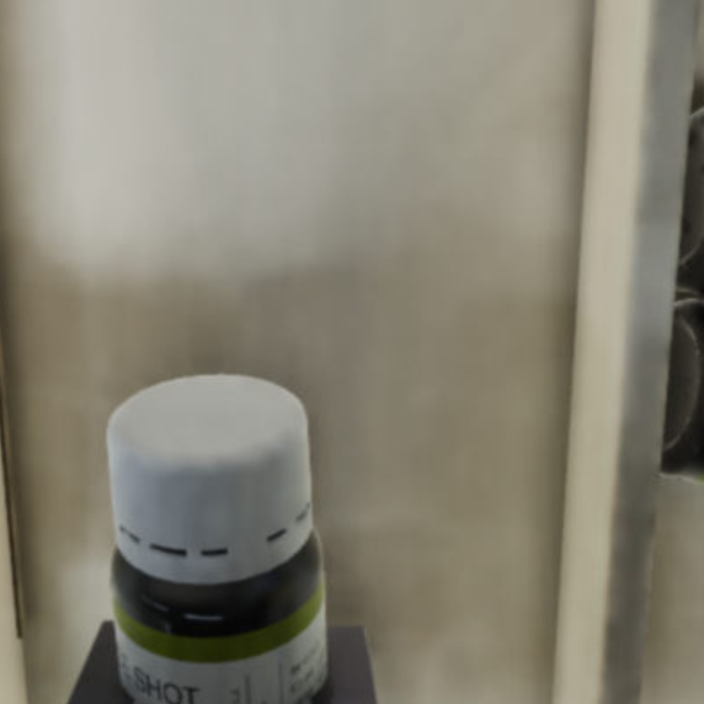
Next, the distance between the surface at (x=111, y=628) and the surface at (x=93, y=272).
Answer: 1.9 inches
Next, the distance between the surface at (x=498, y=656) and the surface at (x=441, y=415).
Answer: 1.6 inches
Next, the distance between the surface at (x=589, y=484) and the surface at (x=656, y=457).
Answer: 0.6 inches
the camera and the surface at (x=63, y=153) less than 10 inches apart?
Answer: yes
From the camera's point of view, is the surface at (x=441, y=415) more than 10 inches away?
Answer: no
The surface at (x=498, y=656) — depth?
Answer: 6.4 inches
